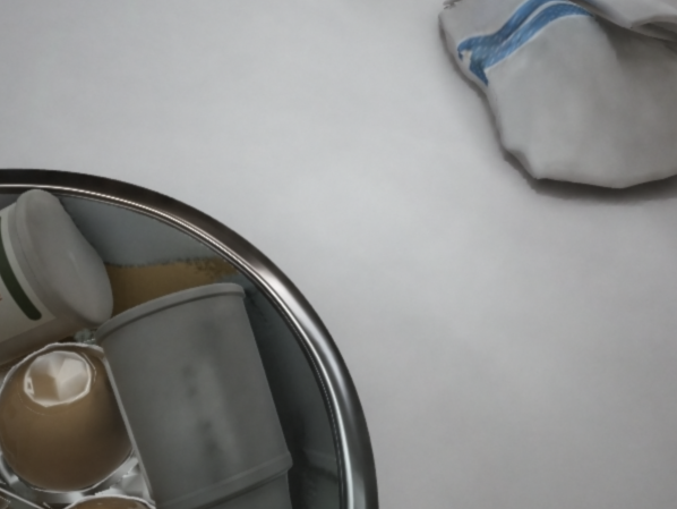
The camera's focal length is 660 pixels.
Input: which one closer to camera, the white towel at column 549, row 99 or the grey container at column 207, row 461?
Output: the grey container
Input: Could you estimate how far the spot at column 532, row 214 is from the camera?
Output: roughly 13 in
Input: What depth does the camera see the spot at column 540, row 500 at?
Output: roughly 10 in
